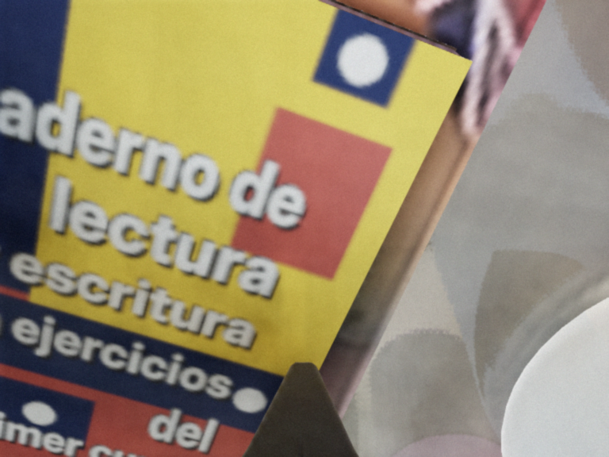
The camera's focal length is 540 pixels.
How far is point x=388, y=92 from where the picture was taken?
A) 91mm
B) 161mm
A)

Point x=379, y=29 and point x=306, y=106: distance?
17mm

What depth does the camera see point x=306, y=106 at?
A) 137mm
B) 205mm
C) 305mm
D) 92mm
D)

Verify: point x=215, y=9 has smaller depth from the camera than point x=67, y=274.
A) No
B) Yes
B)

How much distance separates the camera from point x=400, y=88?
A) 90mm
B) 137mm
A)

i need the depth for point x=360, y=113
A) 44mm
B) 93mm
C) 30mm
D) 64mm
B)

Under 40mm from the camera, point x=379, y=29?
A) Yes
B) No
B)

